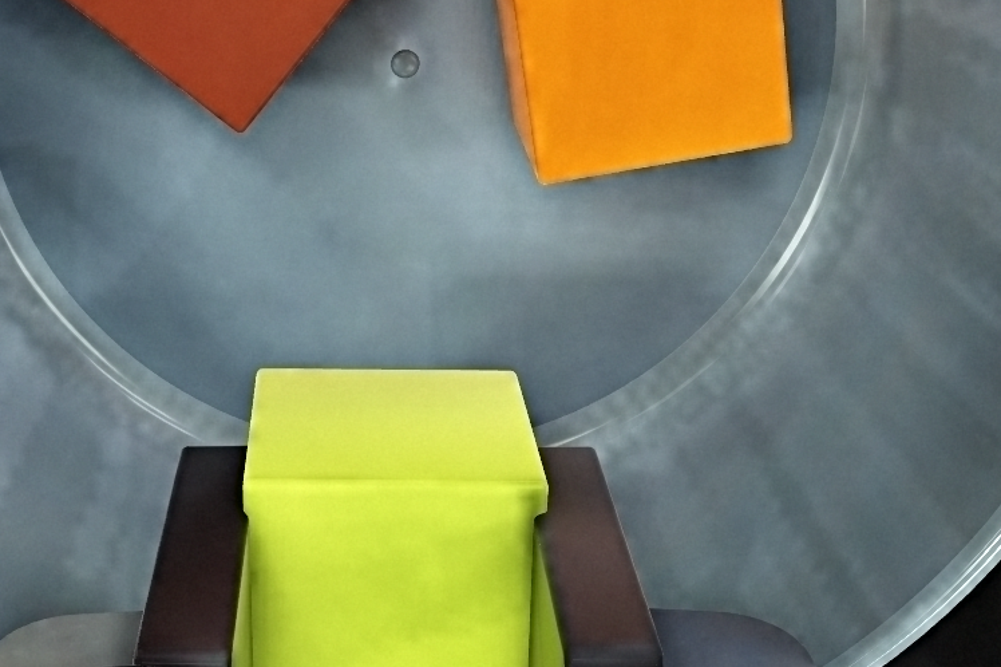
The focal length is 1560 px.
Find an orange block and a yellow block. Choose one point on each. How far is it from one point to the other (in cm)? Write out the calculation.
Orange block: at (589, 0), depth ≈ 15.4 cm
Yellow block: at (423, 494), depth ≈ 13.2 cm
Difference in the image plane ≈ 5.0 cm
Depth difference = 15.4 − 13.2 = 2.2 cm
Total distance = √(difference in the image plane² + depth difference²) = √(5.0² + 2.2²) = 5.5 cm
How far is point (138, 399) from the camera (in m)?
0.197
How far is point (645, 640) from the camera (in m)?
0.113
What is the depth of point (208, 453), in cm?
14.3
